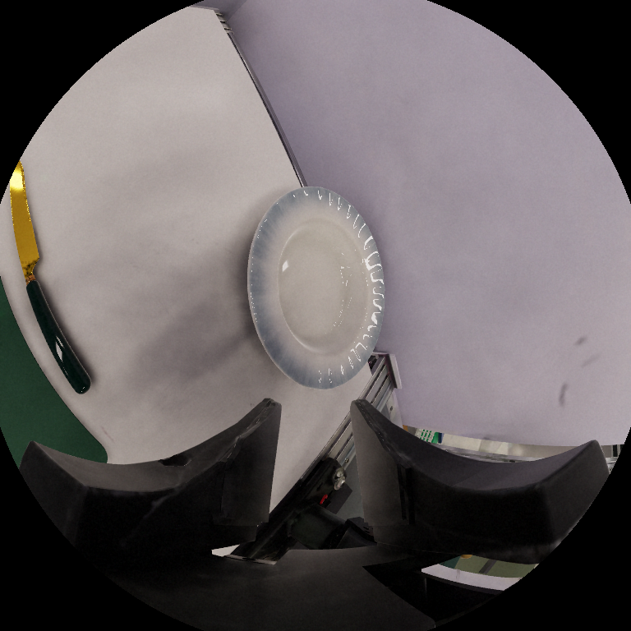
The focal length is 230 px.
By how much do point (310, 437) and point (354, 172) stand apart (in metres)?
0.35

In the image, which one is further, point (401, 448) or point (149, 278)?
point (149, 278)

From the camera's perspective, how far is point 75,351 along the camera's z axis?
0.308 feet

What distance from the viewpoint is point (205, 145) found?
0.16 meters

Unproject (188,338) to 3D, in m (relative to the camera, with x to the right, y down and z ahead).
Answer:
(-0.100, 0.018, 0.162)

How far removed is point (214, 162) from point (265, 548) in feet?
1.44

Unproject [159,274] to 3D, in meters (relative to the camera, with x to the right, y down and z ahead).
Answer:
(-0.117, -0.030, 0.144)

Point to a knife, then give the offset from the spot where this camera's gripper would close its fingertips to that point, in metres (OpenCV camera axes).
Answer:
(79, 381), offset (-0.151, -0.002, -0.031)

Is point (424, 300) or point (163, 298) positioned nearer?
point (163, 298)

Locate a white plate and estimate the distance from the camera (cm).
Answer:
(321, 339), 26.1 cm

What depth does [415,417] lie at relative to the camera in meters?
0.48

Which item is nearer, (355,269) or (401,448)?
(401,448)

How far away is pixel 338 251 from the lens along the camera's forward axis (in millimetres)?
279

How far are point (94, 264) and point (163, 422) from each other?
12.9 cm

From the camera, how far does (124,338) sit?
4.87 inches

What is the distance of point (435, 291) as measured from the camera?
0.972 feet

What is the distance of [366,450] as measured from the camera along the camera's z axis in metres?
0.09

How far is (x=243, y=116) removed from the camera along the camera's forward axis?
18.0 centimetres

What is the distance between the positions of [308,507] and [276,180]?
15.71 inches
